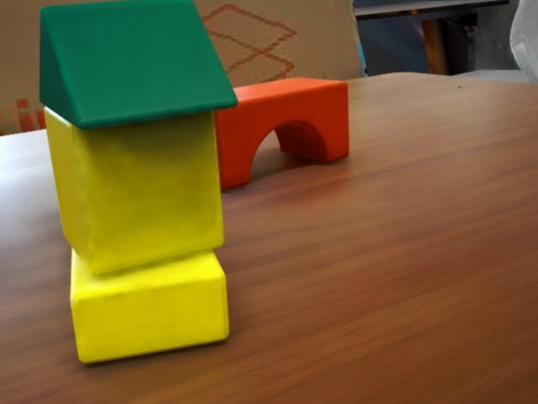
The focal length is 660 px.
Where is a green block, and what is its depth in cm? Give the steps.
Location: (121, 43)
Edge pixels: (39, 69), (218, 56)
Apparent span = sqrt((218 - 39)^2 + (69 - 56)^2) = 179 px
Real span ≈ 3.4 cm
Depth = focal length * real span / apparent span = 660 * 3.4 / 179 = 12.5 cm
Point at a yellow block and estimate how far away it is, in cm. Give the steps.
Location: (98, 307)
Edge pixels: (70, 305), (226, 295)
Apparent span = sqrt((226 - 70)^2 + (305 - 295)^2) = 156 px
Real span ≈ 2.9 cm
Depth = focal length * real span / apparent span = 660 * 2.9 / 156 = 12.3 cm
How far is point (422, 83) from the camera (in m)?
0.426
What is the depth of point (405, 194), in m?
0.212
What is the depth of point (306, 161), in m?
0.260
